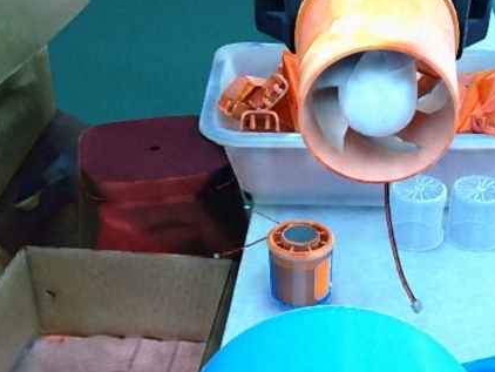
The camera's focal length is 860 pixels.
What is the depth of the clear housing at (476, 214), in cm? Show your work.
True span ~ 7.7 cm
Edge pixels: (472, 250), (482, 176)
Span in the image = sqrt((482 - 472)**2 + (250 - 176)**2) = 75 px
Distance = focal length * true span / span in the image = 860 * 7.7 / 75 = 88.3 cm
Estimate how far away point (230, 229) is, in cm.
152.6
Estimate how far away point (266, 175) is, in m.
0.87
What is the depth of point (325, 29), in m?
0.27
